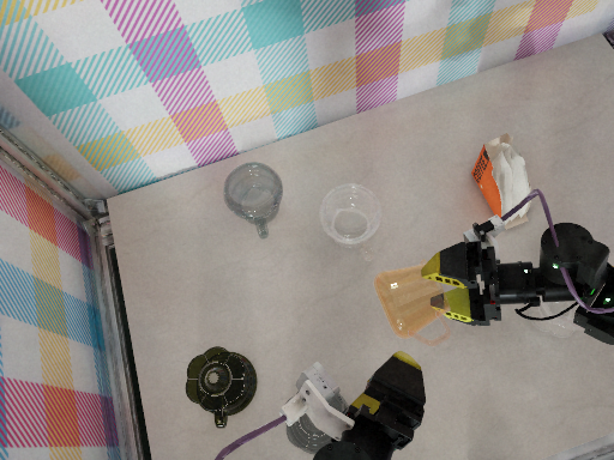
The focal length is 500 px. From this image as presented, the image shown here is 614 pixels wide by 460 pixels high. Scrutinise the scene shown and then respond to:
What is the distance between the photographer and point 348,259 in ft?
3.01

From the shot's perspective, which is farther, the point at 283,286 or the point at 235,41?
the point at 283,286

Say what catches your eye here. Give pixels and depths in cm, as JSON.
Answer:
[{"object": "dark green dripper", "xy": [240, 385], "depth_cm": 77.6}, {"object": "clear glass vessel", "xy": [341, 219], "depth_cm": 84.3}, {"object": "orange pitcher", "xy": [396, 286], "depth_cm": 68.5}, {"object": "grey pitcher", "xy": [256, 191], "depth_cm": 88.0}]

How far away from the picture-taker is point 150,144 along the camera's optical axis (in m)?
0.93

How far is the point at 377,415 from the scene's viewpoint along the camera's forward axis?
1.727 ft

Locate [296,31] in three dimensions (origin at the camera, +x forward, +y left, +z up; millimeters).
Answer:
(800, 16, 320)

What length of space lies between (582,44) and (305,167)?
0.65 m

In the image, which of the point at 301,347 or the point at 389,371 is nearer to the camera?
the point at 389,371

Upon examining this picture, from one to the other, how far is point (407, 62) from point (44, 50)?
2.033 ft

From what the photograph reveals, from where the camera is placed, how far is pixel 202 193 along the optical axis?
1.00m

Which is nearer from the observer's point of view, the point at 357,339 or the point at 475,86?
the point at 357,339

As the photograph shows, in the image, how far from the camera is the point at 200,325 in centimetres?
89.5

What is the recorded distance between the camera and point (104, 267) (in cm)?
101.2

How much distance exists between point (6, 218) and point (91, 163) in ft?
0.66

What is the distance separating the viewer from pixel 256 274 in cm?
92.2

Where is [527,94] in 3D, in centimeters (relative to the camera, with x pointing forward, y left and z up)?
(101.7, -45.1, 27.9)

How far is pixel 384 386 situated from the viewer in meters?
0.53

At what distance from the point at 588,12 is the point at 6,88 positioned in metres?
1.05
